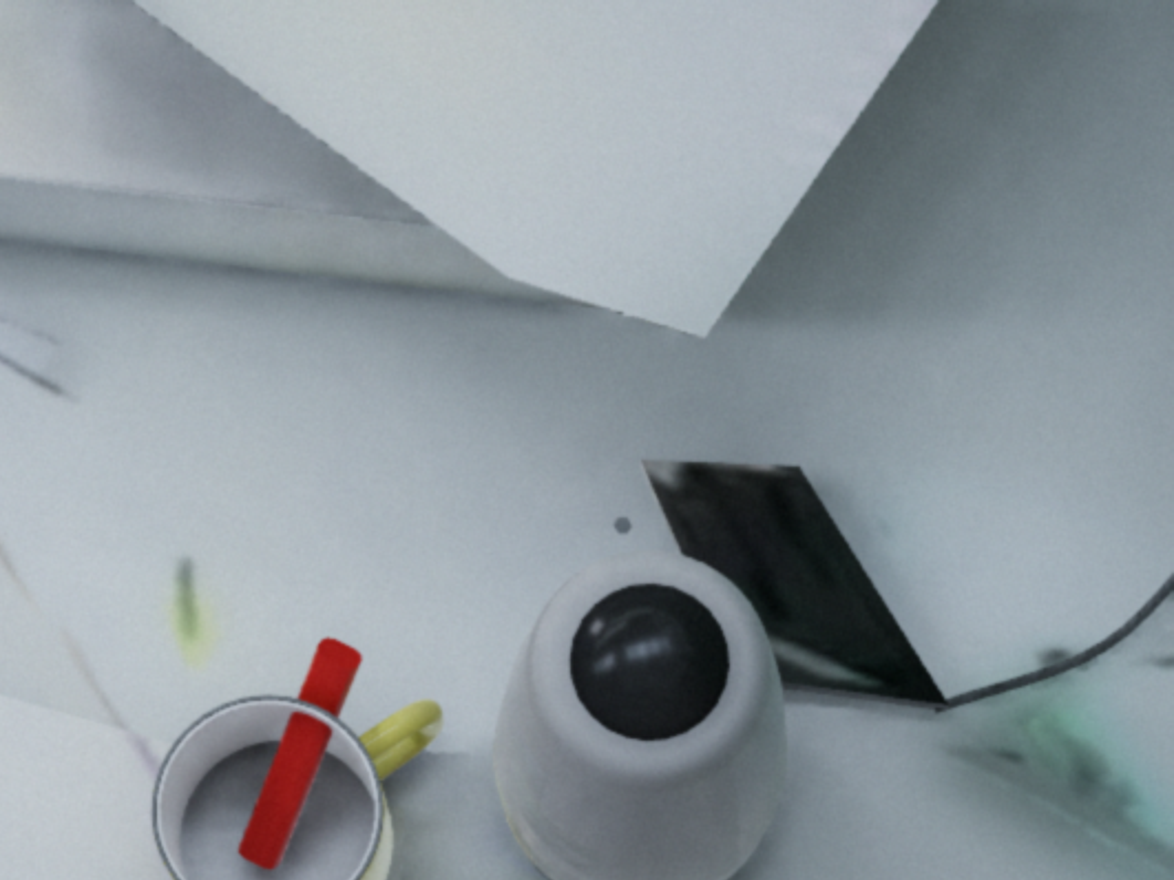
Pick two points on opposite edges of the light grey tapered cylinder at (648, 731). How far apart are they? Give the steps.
Physical size ≈ 10.2 cm
Opposite edges: (495, 731), (787, 731)
Apparent size = 787 - 495 = 292 px
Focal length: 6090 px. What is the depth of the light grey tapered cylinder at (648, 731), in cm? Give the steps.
Depth = focal length × physical size / apparent size = 6090 × 10.2 / 292 = 212.7 cm
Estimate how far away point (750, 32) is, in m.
2.016
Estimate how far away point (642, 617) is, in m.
1.968
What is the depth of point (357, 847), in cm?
222.5
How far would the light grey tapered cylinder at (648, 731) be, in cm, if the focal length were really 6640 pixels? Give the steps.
Depth = focal length × physical size / apparent size = 6640 × 10.2 / 292 = 231.9 cm
